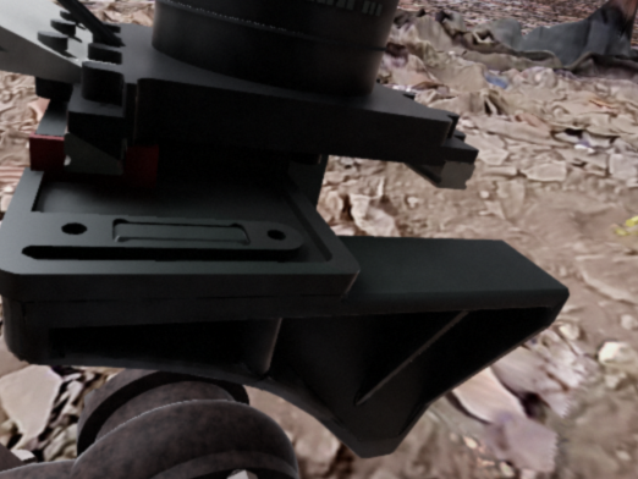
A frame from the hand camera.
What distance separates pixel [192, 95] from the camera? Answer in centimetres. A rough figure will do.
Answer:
8
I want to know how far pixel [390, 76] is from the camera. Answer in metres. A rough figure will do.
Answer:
0.82
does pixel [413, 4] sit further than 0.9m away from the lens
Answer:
Yes.
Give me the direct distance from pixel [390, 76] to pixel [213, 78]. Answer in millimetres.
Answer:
799
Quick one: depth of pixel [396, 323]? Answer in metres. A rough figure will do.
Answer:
0.11
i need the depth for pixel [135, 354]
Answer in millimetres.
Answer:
65
